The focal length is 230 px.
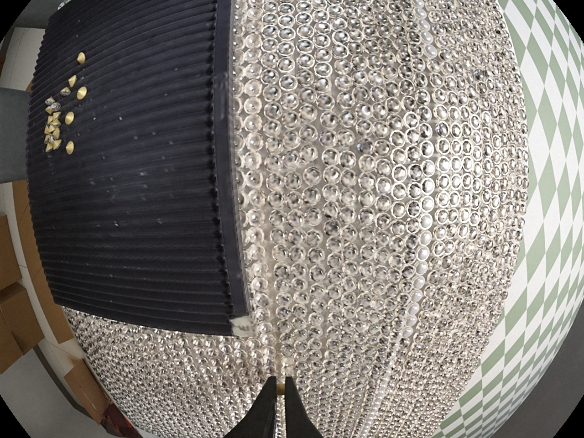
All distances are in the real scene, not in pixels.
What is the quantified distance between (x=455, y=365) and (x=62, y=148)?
0.856ft

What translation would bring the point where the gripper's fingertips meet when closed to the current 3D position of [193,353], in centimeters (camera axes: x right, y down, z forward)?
(-4.9, -0.5, 1.3)

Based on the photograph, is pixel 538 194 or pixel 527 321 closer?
pixel 538 194

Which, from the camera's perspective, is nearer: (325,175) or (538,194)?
(325,175)

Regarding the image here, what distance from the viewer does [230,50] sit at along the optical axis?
0.221ft

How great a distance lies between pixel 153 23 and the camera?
62mm

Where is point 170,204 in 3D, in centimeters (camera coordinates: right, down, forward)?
(-4.5, -0.5, 7.8)

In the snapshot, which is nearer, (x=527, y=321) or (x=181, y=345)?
(x=181, y=345)

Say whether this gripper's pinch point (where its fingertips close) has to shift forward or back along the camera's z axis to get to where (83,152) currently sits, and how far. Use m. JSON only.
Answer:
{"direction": "back", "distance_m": 0.018}

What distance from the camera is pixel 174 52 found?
0.07 meters

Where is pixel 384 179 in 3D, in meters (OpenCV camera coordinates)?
(0.034, -0.014, 0.081)

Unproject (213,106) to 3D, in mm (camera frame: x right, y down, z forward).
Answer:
(-27, -39, 71)

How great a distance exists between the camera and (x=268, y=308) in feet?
0.32

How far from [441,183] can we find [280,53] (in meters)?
0.08

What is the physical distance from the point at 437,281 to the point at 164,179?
0.12m

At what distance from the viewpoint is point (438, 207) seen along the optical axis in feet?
0.29

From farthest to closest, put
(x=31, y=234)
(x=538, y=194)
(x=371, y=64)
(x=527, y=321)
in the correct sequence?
(x=31, y=234) → (x=527, y=321) → (x=538, y=194) → (x=371, y=64)

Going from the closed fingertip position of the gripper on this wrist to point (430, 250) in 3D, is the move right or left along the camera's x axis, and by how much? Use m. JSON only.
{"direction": "right", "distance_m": 0.067}

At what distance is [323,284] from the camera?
0.10 meters

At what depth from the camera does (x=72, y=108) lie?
0.07 m

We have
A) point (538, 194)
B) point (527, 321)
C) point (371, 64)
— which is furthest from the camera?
point (527, 321)

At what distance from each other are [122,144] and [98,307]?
0.296 ft

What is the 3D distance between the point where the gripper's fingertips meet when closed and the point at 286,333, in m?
0.03

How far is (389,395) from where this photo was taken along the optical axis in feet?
0.36

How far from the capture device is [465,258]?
9.0 centimetres

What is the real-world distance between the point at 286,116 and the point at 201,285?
0.235 ft

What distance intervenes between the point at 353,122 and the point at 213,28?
66 mm
